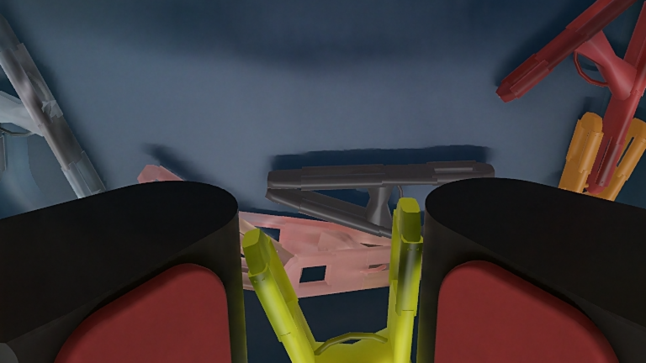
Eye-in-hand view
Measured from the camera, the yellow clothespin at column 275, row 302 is 11.5 centimeters away.
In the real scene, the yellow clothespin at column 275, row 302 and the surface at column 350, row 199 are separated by 11.3 centimeters, point to point.
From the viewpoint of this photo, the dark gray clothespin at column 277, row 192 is 21.2 centimeters away.
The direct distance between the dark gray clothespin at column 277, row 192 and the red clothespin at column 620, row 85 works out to 10.8 centimeters.
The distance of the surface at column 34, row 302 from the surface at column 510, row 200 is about 7.1 centimeters.
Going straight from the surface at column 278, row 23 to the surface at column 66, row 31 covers 6.5 centimeters.
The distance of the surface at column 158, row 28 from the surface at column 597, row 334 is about 16.4 centimeters.
